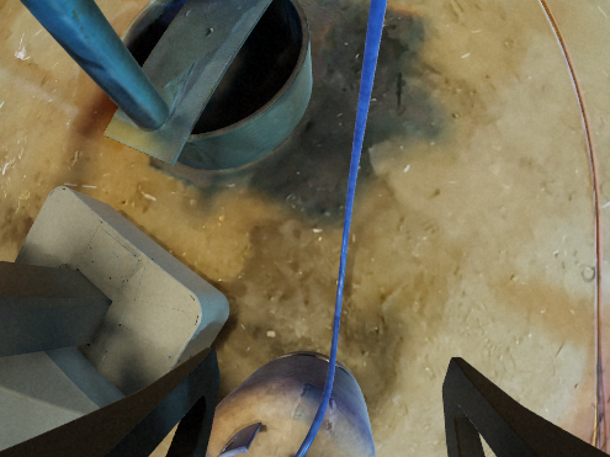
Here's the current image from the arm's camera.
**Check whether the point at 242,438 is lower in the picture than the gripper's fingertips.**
Yes.

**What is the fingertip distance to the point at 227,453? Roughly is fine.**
Estimated at 0.41 m.

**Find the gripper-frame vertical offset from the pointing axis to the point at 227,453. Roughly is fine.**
Move the gripper 0.34 m down.

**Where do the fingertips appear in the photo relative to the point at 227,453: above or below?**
The fingertips appear above the point at 227,453 in the photo.

